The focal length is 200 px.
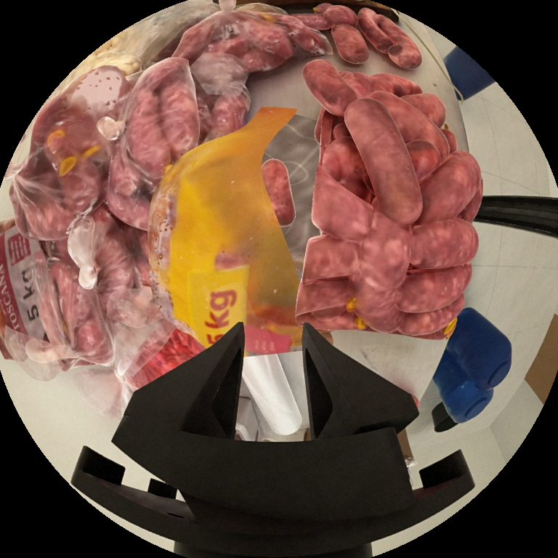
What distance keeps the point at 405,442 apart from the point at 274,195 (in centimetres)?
51.1

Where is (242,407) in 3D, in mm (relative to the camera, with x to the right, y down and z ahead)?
(-73, 257, 343)

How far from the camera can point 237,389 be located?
90mm

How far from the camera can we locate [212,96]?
17.4cm

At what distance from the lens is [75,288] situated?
0.492ft

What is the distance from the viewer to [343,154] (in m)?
0.14

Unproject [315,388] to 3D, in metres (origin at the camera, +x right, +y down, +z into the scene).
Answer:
(0.018, 0.054, 0.089)

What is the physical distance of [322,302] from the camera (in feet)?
0.60

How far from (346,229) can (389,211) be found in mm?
37

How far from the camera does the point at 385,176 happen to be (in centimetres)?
11.8

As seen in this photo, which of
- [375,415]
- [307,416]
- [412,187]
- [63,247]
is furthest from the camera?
[307,416]

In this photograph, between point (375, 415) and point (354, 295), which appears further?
point (354, 295)

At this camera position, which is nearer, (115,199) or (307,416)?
(115,199)

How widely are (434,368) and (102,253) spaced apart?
1.770ft

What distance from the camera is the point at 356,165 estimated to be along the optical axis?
0.486ft

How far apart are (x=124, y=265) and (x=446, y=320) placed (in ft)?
1.23

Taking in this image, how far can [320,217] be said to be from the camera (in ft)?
0.49
